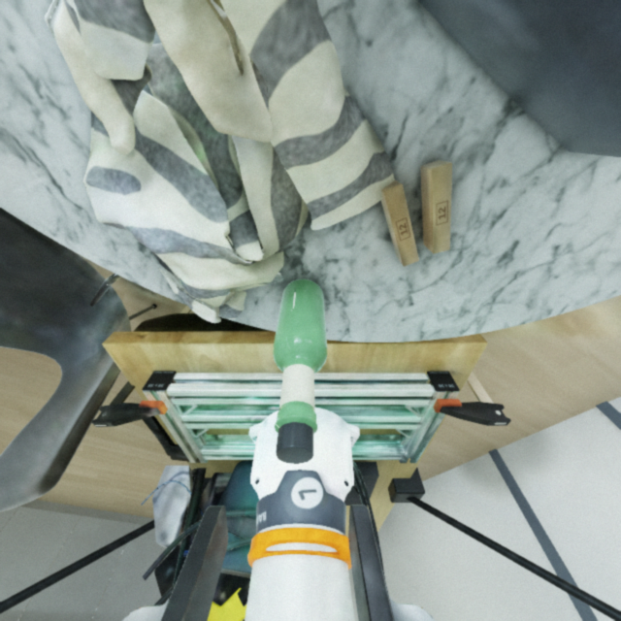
Query: Looking at this photo, is the striped cloth near x=224, y=89 or the green bottle near x=298, y=327 farther from where the picture was taken?
Result: the green bottle
Query: Is the separation between the surface at x=300, y=239 and the camera under 10 centimetres? True or false?
Result: false
Query: The surface at x=150, y=179 is how far from the camera (cm)? Say it as you would aloud.
Result: nineteen centimetres
Query: Estimate depth: the surface at x=254, y=85. Give it in cm. Say it as you would aloud.
Result: twelve centimetres
Query: Which object has the greater depth, the surface at x=575, y=24 or the surface at x=47, y=452?
Result: the surface at x=47, y=452
Query: nearer the camera? the surface at x=504, y=359 or the surface at x=410, y=411
Result: the surface at x=410, y=411
Query: distance the green bottle near x=298, y=327 and the striped cloth near x=224, y=89
Give it in cm. Say it as you would aloud.
Result: fifteen centimetres
